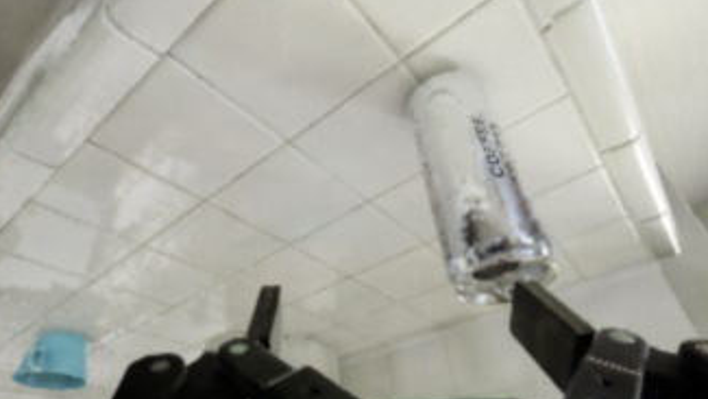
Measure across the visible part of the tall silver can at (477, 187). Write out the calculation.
Physical span ≈ 5.5 cm
Endpoints: (429, 207), (519, 170)
Apparent span = √((519 - 429)² + (207 - 170)²) = 97 px
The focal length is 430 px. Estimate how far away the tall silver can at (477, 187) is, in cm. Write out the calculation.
Distance = focal length × physical span / apparent span = 430 × 5.5 / 97 = 24.4 cm
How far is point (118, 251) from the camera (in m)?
0.47
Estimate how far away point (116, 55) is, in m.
0.28
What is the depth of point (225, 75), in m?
0.30
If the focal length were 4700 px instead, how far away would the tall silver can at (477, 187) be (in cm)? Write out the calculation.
Distance = focal length × physical span / apparent span = 4700 × 5.5 / 97 = 266.5 cm
